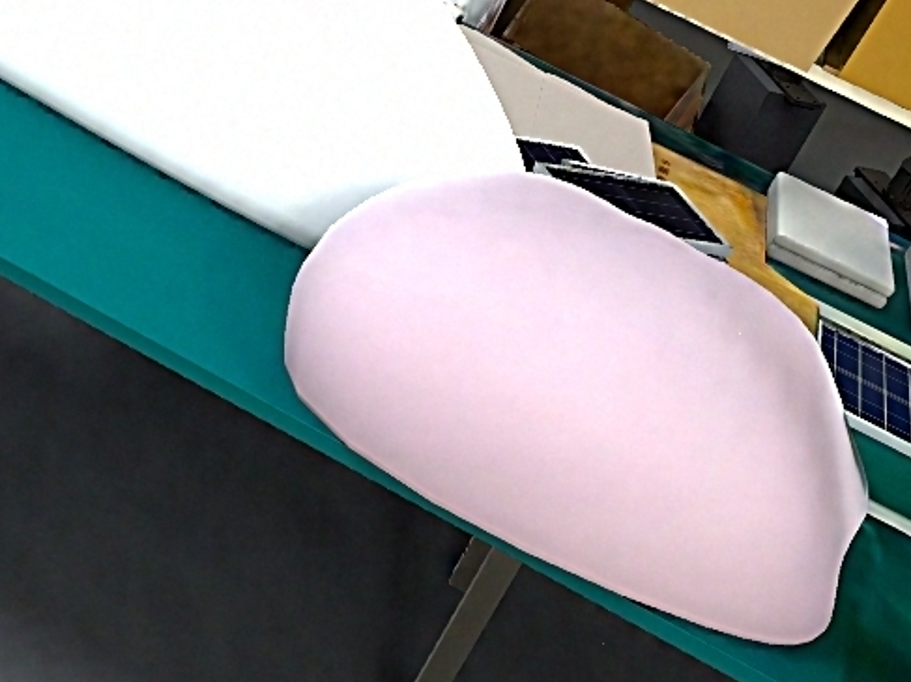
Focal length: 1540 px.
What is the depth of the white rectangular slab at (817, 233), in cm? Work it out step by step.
True size ~ 19.7 cm
Opposite edges: (767, 210), (892, 269)
Apparent size = sqrt((892 - 767)**2 + (269 - 210)**2) = 138 px
Distance = focal length * true size / apparent size = 1540 * 19.7 / 138 = 219.8 cm
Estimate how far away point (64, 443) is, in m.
2.499
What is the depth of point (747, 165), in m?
2.529
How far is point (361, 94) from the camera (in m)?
1.746
